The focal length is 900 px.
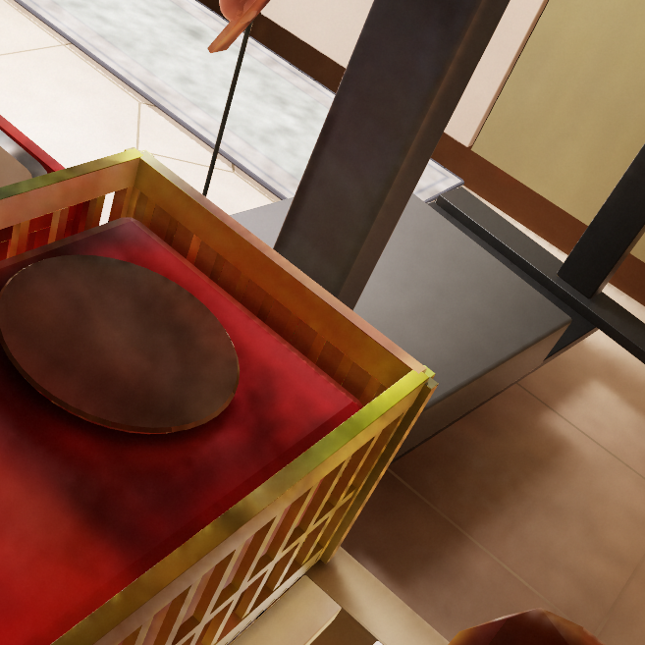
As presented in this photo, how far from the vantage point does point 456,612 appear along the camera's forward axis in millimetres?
1113

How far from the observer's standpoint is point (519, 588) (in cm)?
117.9

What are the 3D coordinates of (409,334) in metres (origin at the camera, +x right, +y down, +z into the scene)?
(0.112, 0.016, 1.179)

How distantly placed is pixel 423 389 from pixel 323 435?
0.204 feet

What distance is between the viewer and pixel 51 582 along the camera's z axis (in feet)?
1.20

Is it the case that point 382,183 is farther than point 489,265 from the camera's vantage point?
No

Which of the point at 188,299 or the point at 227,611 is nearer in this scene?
the point at 227,611

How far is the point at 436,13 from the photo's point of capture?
603 mm

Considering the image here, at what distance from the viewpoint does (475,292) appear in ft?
4.31

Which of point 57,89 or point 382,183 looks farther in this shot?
point 57,89

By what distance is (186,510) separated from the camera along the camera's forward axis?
1.370ft

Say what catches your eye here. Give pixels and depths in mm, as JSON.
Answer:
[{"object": "yellow crate", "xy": [377, 375], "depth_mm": 520}]

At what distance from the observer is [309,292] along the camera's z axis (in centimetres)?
52.8

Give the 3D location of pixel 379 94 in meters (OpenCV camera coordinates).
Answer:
(0.039, -0.160, 0.649)

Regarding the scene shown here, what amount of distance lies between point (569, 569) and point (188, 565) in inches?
39.06

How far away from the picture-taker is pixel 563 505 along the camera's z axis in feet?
4.37

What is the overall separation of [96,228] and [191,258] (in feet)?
0.21

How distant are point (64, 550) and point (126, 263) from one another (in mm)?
195
